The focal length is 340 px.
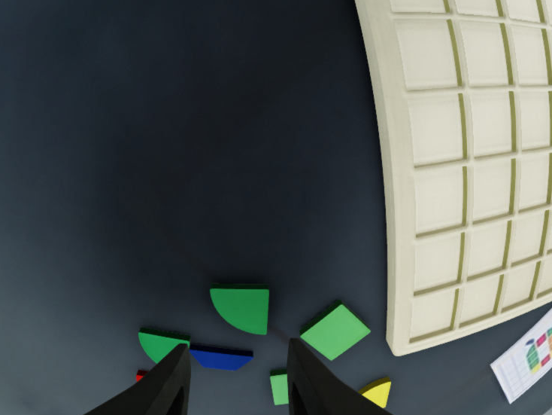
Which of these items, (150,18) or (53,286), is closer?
(150,18)

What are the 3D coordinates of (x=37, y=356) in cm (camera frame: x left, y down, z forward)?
(13.8, 8.8, 14.6)

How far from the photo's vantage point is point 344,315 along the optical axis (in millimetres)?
143

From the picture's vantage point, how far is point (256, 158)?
0.401 ft

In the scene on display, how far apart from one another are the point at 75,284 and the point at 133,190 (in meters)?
0.057

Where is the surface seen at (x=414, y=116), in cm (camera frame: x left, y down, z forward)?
(-5.2, -3.4, 11.5)

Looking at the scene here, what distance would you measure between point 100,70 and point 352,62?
0.094m

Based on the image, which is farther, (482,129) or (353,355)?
(353,355)

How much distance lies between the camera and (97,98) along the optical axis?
0.358ft

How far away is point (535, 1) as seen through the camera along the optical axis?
0.331ft

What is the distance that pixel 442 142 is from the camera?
0.119 meters

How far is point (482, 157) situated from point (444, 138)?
20 millimetres

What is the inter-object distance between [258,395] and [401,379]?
0.274 feet

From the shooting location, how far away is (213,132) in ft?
0.387

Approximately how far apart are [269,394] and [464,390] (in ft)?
0.449

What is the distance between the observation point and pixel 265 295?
13.6cm

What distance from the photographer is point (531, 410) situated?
0.213 metres

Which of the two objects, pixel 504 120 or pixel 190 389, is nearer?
pixel 504 120

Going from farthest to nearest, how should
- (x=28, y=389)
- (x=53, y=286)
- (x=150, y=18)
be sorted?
(x=28, y=389) → (x=53, y=286) → (x=150, y=18)

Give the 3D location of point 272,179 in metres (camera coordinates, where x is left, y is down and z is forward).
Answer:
(0.001, -0.010, 0.125)

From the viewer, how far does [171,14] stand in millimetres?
102

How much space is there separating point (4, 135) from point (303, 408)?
0.513 ft

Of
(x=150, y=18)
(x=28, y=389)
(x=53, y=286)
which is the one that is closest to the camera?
(x=150, y=18)
